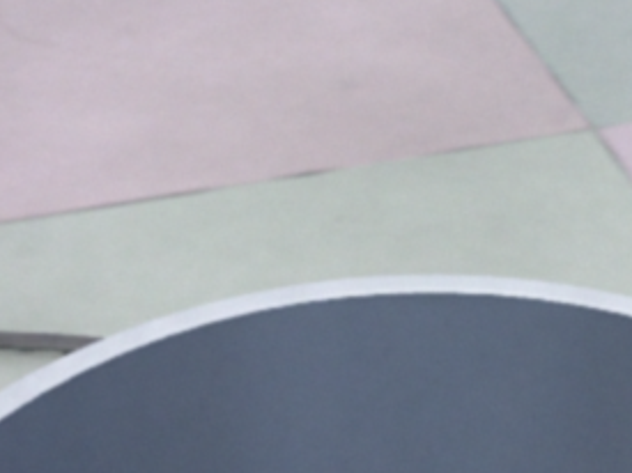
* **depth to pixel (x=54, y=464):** 91 mm
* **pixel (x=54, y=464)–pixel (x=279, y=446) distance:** 15 mm
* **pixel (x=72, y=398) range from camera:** 90 mm
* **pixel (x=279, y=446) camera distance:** 100 mm
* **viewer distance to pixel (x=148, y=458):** 96 mm
